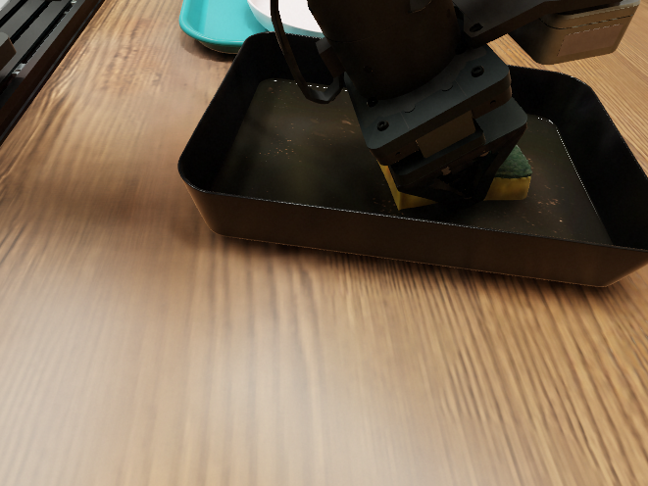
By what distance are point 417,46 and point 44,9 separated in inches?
15.36

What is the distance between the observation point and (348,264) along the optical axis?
227mm

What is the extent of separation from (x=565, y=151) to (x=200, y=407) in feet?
1.016

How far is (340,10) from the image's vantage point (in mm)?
153

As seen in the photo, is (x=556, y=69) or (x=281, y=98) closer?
(x=281, y=98)

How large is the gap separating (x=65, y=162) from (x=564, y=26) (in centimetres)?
29.4

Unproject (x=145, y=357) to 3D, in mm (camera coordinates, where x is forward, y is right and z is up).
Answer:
(185, -83, -53)

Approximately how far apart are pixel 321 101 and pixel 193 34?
0.205m

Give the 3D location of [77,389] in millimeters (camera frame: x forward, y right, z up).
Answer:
(174, -107, -64)

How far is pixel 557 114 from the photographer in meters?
0.317

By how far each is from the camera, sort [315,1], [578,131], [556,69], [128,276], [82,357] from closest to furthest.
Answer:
[315,1]
[82,357]
[128,276]
[578,131]
[556,69]

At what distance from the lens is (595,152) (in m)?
0.270

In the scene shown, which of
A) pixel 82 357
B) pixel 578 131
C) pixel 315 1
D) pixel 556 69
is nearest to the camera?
pixel 315 1

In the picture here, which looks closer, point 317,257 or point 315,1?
point 315,1

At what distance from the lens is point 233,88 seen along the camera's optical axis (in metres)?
0.271

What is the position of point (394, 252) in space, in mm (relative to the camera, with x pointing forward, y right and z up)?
(219, 40, -5)

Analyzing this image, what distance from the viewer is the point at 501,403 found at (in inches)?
7.17

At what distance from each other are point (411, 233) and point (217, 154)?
5.17 inches

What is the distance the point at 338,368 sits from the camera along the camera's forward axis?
18.7 cm

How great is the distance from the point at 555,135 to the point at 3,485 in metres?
0.393

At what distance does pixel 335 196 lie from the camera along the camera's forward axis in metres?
0.249

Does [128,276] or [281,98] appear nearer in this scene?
[128,276]

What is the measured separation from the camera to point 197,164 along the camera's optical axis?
22.2 centimetres
